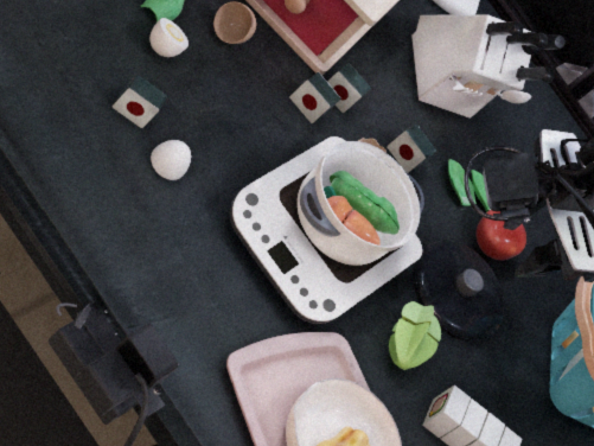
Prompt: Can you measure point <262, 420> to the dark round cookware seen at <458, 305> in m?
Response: 0.29 m

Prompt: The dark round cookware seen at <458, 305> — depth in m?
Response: 1.78 m

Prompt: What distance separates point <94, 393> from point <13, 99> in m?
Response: 0.29 m

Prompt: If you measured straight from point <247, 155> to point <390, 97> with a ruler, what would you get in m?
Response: 0.23 m

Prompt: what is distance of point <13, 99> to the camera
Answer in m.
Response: 1.61 m

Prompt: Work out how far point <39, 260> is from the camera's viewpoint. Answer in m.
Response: 1.56 m

